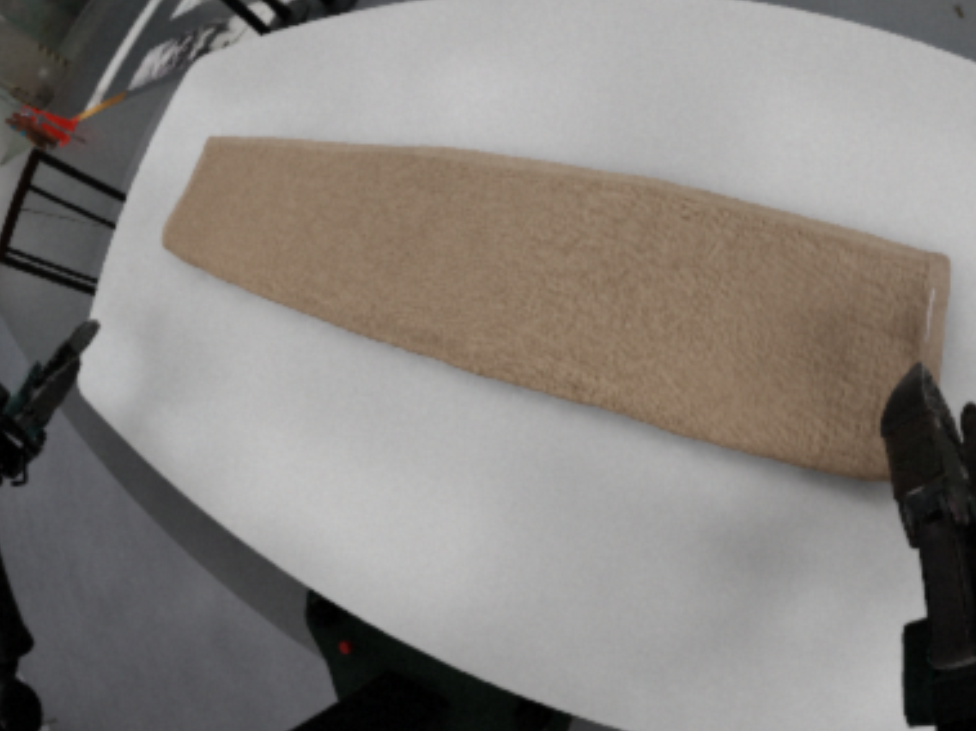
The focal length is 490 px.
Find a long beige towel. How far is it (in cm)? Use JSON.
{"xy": [797, 379], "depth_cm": 28.1}
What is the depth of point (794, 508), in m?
0.278
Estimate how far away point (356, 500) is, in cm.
35.3
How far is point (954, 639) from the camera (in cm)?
11.0
